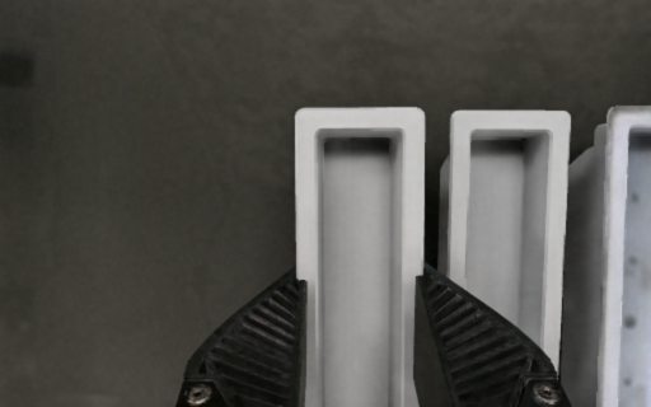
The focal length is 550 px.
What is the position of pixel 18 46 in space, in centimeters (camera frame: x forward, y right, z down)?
(19.3, -10.8, -5.5)

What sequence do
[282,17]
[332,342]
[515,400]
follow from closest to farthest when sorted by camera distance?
1. [515,400]
2. [332,342]
3. [282,17]

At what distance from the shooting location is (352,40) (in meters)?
0.19

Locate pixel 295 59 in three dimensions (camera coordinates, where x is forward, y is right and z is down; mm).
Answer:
(193, -10, -51)

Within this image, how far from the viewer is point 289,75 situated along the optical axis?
19.4 centimetres

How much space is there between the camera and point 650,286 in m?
0.18

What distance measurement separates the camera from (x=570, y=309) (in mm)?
195

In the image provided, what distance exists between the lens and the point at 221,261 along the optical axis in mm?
201

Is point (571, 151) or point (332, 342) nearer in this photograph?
point (332, 342)

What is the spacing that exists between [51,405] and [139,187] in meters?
0.09

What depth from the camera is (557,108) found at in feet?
0.64

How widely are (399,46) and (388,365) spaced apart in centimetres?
10.7

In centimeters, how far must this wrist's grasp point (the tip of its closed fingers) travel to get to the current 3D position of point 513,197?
6.1

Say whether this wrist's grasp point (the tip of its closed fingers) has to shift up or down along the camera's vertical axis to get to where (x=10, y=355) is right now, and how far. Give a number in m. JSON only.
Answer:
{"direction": "down", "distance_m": 0.028}

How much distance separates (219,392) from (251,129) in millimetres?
106

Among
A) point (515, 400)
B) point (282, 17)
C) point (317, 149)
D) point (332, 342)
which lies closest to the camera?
point (515, 400)

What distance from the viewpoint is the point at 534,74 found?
0.19m

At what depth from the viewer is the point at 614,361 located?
16.4 centimetres

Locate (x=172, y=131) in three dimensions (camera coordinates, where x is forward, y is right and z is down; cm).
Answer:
(19.6, -5.5, -2.6)

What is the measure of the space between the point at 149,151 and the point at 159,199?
0.02 meters

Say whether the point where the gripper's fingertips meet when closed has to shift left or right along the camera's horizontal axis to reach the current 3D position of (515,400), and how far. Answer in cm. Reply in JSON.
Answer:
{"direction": "right", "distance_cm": 2.9}

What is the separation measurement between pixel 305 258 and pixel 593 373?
10.5cm

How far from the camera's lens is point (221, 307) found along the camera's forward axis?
0.20m

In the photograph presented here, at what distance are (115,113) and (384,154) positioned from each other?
0.10 m

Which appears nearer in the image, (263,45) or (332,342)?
(332,342)

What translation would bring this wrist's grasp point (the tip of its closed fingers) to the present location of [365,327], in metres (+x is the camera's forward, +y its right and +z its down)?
(0.006, 0.003, 0.009)
